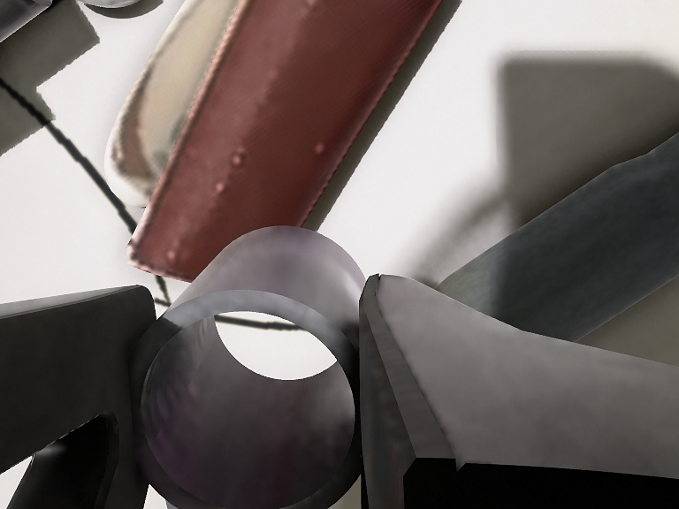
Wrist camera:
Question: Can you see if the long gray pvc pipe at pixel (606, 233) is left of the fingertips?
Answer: No.

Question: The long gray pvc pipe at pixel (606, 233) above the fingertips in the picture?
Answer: Yes.

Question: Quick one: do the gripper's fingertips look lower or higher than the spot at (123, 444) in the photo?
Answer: Higher.

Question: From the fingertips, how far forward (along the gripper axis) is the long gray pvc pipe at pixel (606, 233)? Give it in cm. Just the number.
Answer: 6.6

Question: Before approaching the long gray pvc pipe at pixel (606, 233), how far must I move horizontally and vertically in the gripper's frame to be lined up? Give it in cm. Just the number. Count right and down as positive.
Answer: [5.5, 1.6]

